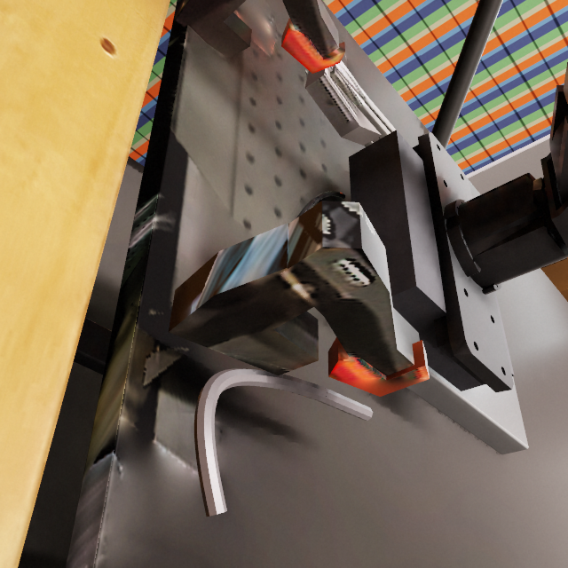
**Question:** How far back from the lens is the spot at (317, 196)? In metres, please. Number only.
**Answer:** 0.449

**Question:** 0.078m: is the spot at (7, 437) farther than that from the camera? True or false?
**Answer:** true

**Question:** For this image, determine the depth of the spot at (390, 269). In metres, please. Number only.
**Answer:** 0.380

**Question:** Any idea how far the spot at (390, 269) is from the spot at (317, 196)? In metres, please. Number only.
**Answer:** 0.097

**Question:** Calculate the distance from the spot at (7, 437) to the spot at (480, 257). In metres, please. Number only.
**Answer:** 0.315

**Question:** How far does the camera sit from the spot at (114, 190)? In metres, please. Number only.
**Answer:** 0.258

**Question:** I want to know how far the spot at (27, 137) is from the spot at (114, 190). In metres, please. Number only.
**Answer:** 0.040

